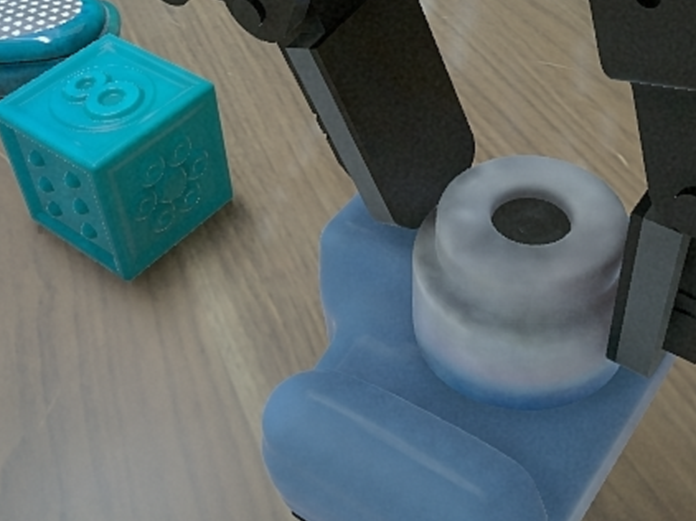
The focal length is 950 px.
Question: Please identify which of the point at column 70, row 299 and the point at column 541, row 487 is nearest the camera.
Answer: point at column 541, row 487

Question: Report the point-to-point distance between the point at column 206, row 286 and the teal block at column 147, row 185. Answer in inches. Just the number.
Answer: 1.6

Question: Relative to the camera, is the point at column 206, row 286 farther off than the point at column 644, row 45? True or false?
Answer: True.

